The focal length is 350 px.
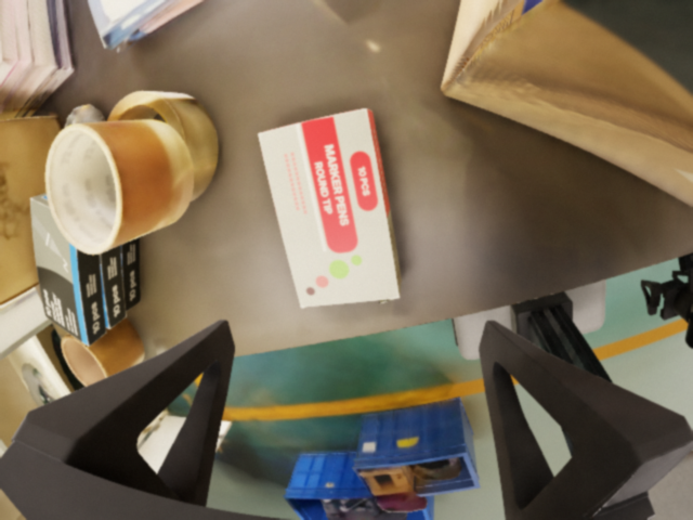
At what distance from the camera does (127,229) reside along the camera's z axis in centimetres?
18.7

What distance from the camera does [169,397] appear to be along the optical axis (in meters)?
0.076

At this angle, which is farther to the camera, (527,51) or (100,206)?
(100,206)

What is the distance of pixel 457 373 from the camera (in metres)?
1.211

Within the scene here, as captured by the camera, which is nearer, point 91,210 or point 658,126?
point 658,126

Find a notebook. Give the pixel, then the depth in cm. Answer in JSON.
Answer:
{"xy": [38, 35], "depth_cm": 21.0}

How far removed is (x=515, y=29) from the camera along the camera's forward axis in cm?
7.0

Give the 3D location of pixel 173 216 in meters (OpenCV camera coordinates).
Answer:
(-0.126, -0.032, 0.236)

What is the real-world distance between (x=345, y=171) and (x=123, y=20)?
23.3 centimetres

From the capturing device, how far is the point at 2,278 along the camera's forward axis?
22.3 centimetres

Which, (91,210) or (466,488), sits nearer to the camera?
(91,210)

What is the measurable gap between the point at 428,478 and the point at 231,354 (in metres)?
1.325

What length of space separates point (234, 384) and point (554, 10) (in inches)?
63.00

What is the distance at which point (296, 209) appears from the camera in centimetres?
24.9

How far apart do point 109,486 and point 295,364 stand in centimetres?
135.0

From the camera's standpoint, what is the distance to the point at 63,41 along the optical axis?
24.3 centimetres

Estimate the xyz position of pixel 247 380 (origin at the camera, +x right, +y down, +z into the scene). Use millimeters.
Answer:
(-424, 516, 1410)

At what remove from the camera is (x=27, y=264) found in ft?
0.833

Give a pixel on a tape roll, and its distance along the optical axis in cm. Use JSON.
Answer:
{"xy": [89, 202], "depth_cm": 21.8}
